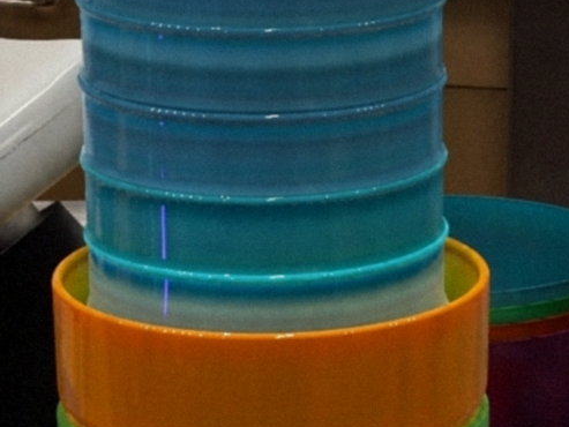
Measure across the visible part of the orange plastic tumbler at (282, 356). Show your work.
Real size: about 8.5 cm
Edge pixels: (56, 361), (487, 352)
Apparent size = sqrt((487 - 56)^2 + (361 - 352)^2) = 431 px
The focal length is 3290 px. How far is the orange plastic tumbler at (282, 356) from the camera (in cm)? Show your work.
Distance from the camera = focal length * real size / apparent size = 3290 * 8.5 / 431 = 64.9 cm
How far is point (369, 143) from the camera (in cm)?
62.7
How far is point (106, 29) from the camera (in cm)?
62.9
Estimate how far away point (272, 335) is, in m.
0.62
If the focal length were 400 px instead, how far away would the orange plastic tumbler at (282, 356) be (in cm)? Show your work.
Distance from the camera = focal length * real size / apparent size = 400 * 8.5 / 431 = 7.9 cm
